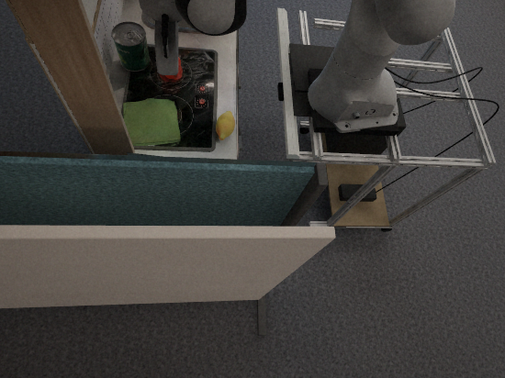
Query: What's the minimum gripper opening that fits around the tin can seen at (121, 34)?
A) 206 millimeters
B) 141 millimeters
C) 65 millimeters
D) 96 millimeters
Result: C) 65 millimeters
Query: Estimate depth: the yellow produce seen at (227, 120).
A) 391 millimeters
B) 749 millimeters
Result: B) 749 millimeters
